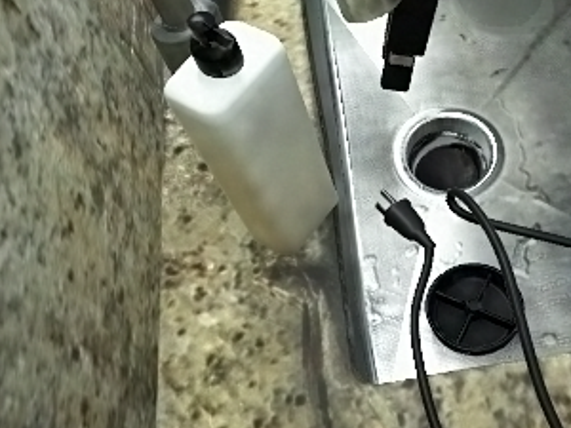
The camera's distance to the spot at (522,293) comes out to 60.5 centimeters.
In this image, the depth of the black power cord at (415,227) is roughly 49.4 centimeters.
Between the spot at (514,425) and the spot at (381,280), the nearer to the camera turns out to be the spot at (514,425).
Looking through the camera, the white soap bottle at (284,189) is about 44.6 centimeters away.
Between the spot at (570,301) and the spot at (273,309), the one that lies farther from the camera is the spot at (570,301).
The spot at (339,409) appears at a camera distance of 44.7 centimeters.
